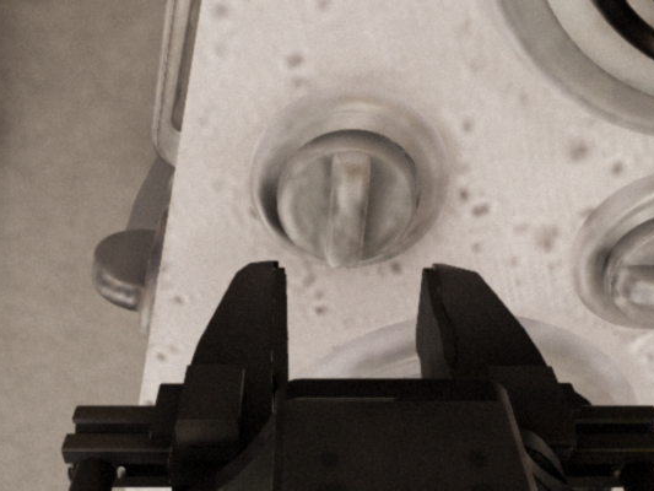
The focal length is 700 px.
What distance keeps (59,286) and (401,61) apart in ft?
2.961

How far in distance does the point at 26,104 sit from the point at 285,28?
29.62 inches

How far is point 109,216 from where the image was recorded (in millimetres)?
914

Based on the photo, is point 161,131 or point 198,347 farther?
point 161,131

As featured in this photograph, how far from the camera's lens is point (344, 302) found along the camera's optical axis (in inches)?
8.44

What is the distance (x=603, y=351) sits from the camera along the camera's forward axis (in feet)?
0.747

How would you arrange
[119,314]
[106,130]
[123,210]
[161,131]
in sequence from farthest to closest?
1. [119,314]
2. [123,210]
3. [106,130]
4. [161,131]

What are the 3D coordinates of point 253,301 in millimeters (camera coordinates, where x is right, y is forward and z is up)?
(-14, 136, -11)

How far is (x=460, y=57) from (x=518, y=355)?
8.0cm

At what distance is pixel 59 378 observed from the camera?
1.078 metres

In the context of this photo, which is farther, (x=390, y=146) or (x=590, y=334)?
(x=590, y=334)

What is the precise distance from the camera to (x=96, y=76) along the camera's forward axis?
80.7 cm

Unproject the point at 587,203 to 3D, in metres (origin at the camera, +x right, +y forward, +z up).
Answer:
(0.072, 0.196, 0.012)

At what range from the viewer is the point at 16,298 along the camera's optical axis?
0.988 meters

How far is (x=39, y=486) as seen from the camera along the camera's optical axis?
48.23 inches

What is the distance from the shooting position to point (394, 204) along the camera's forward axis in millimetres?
179
